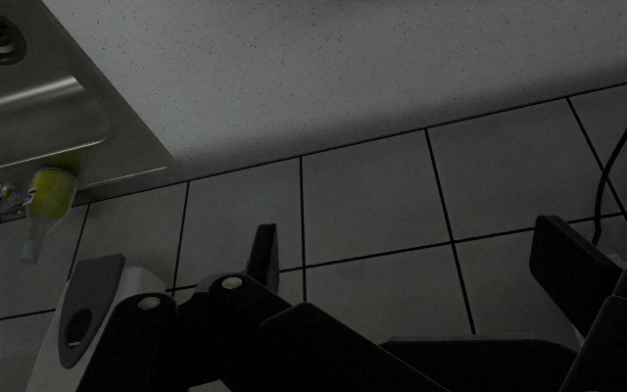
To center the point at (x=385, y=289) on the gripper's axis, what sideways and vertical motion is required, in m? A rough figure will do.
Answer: Right 0.06 m / down 0.26 m
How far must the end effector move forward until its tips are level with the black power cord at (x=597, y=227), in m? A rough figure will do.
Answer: 0.30 m
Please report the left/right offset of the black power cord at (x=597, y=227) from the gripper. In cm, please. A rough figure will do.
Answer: Right 27 cm
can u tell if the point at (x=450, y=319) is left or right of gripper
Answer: Right
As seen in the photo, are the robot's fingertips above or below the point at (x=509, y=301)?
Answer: Above
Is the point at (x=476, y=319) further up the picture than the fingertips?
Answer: No
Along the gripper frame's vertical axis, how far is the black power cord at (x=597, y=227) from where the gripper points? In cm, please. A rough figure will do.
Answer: Down 14 cm
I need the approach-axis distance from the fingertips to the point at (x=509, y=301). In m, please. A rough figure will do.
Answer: 0.31 m
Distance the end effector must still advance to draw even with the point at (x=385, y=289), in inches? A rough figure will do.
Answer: 14 in
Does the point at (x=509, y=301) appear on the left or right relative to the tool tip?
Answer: Right
